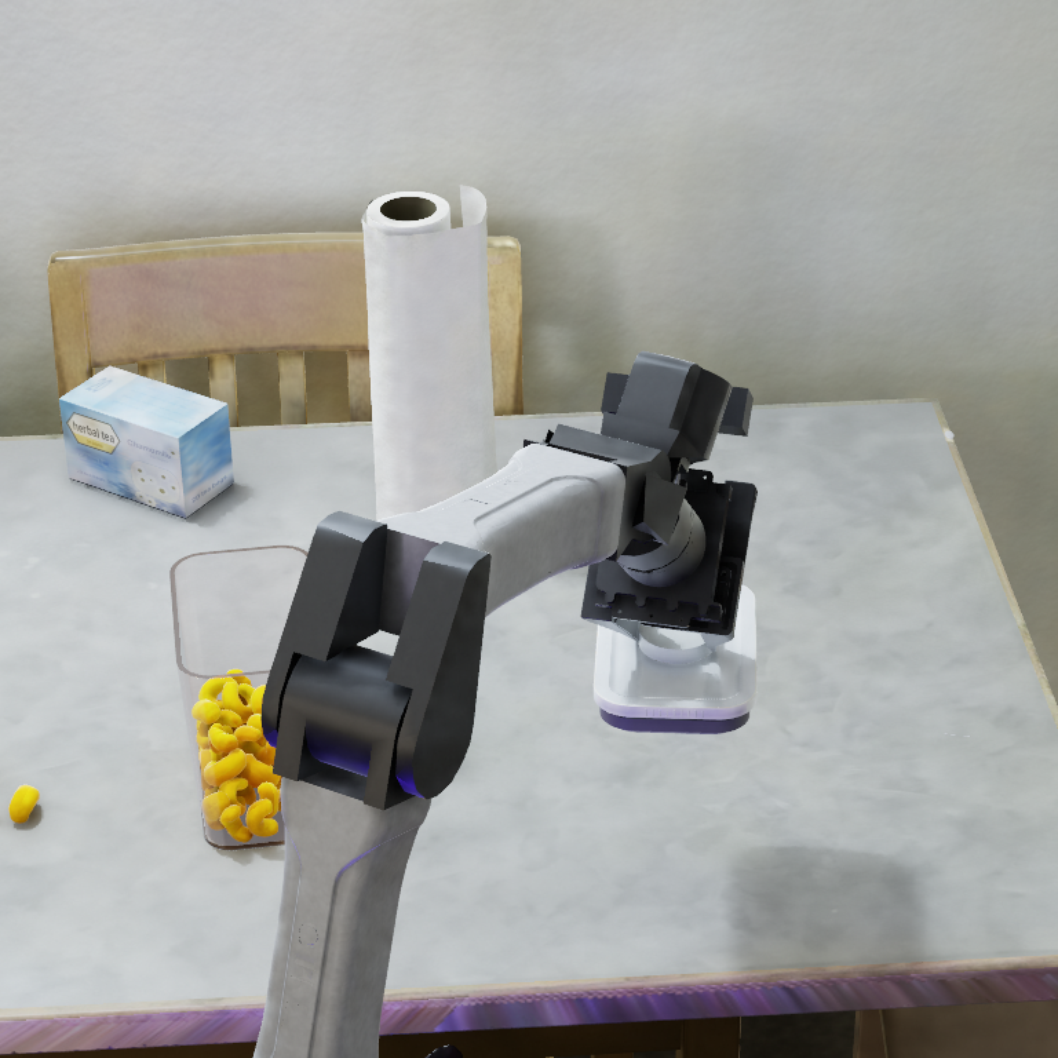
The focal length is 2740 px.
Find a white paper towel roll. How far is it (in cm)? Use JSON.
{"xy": [412, 434], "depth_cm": 219.9}
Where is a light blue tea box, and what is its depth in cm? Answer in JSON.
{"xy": [182, 438], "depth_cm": 224.5}
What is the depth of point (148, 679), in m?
2.090
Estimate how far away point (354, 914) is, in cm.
138.4
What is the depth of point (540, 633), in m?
2.137
